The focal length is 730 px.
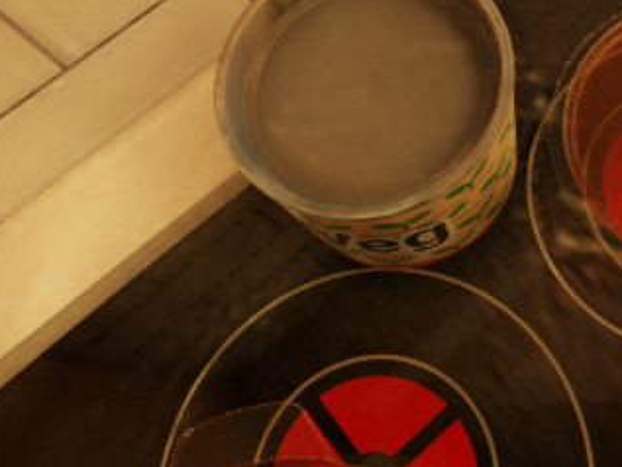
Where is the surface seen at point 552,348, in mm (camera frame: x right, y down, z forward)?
(63, 29, 182)

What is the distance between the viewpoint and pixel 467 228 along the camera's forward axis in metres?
0.180

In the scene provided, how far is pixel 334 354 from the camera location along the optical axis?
199mm

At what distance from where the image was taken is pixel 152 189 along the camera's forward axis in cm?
23.1

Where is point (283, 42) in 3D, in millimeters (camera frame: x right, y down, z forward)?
(-5, -46, 173)

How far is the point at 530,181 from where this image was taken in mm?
193

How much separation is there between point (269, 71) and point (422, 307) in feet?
0.239

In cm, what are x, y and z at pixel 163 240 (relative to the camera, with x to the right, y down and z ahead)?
(-3.7, 0.0, 22.1)

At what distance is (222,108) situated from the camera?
6.43 inches

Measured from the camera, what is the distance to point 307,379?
19.9 centimetres

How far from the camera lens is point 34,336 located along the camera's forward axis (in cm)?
22.5

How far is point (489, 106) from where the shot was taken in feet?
0.506

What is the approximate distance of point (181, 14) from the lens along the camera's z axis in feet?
0.694
